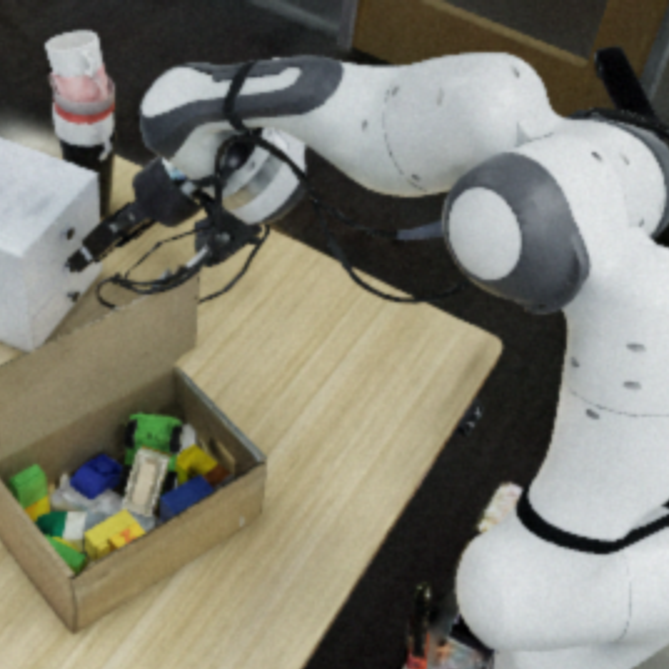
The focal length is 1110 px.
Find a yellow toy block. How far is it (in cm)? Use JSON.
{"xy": [96, 542], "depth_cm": 107.0}
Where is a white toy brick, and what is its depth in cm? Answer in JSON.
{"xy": [143, 485], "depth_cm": 116.1}
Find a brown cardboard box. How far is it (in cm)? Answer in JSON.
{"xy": [56, 383], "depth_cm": 107.9}
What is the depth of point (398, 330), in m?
1.444
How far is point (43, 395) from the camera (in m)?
1.079
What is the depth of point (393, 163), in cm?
92.1
